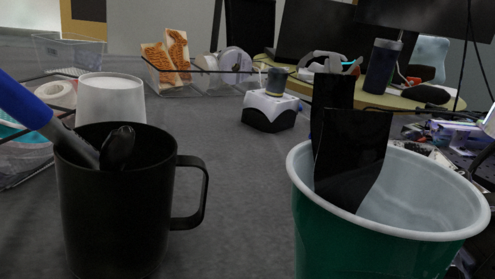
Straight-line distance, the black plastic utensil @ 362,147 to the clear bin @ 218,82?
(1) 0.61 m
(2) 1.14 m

(1) 0.61 m

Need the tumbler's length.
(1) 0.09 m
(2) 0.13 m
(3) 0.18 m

(3) 0.18 m

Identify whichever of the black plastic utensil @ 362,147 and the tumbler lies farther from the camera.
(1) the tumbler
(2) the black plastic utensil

(1) the tumbler

